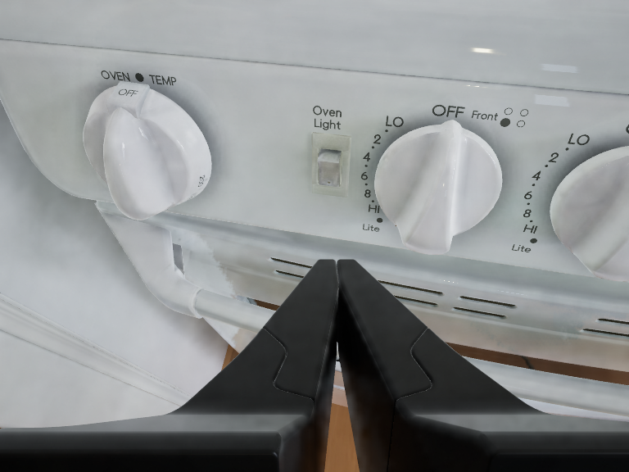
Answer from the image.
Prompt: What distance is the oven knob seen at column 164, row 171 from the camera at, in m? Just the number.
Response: 0.205

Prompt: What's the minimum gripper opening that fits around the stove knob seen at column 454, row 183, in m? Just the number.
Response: 0.051

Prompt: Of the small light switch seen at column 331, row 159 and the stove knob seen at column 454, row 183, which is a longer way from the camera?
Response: small light switch

